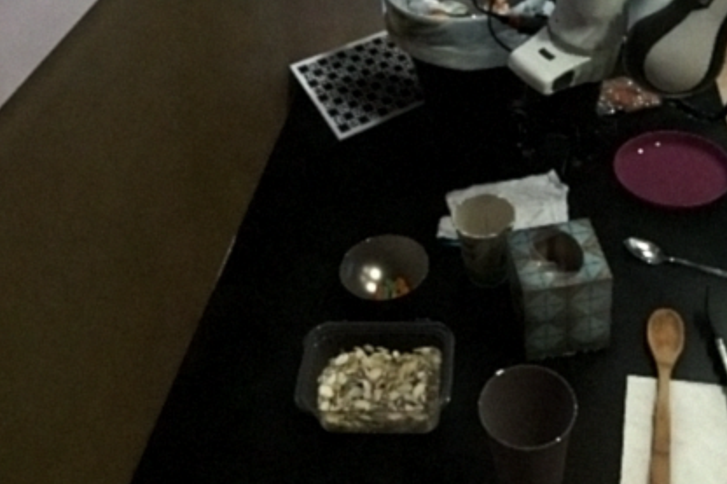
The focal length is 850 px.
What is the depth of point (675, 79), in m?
0.84
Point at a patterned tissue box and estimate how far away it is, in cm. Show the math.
Location: (558, 299)
Opposite edges: (549, 223), (571, 352)
Size in pixels = sqrt((571 - 549)**2 + (352 - 223)**2) = 131 px
Actual size ~ 16.8 cm
Depth = focal length * actual size / size in pixels = 850 * 16.8 / 131 = 109.0 cm
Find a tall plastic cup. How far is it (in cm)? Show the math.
Location: (533, 411)
Opposite edges: (489, 444), (567, 444)
Size in pixels = 567 - 489 = 78 px
Actual size ~ 7.7 cm
Depth = focal length * actual size / size in pixels = 850 * 7.7 / 78 = 83.9 cm
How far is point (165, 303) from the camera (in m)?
1.11
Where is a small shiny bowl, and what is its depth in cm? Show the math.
Location: (404, 261)
Opposite edges: (340, 273), (427, 273)
Size in pixels = 427 - 340 = 87 px
Actual size ~ 12.2 cm
Depth = focal length * actual size / size in pixels = 850 * 12.2 / 87 = 119.2 cm
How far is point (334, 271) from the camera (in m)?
1.26
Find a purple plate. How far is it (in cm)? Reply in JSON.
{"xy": [649, 166], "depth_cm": 139.2}
